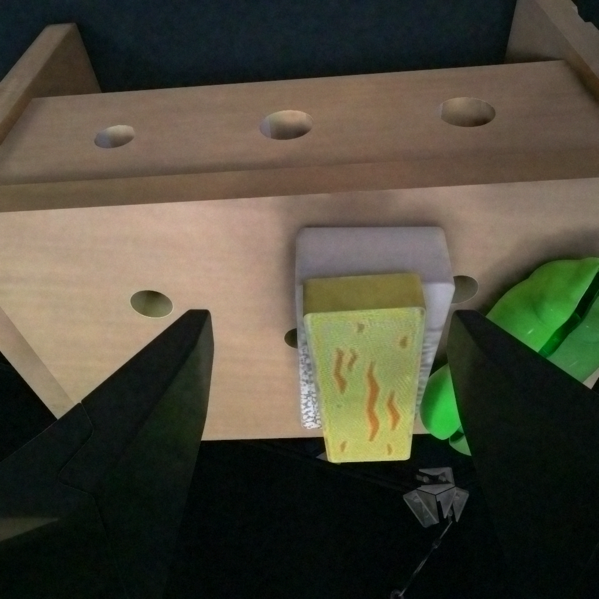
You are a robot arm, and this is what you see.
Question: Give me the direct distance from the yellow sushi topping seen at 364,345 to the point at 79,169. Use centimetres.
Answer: 9.7 cm.

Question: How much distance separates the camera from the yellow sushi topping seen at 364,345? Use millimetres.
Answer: 124 mm.

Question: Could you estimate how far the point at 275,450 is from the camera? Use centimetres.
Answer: 47.6 cm.

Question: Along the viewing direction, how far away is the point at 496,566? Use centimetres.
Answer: 48.5 cm.

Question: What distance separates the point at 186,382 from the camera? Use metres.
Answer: 0.087 m.

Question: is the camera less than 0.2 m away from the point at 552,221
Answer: Yes.

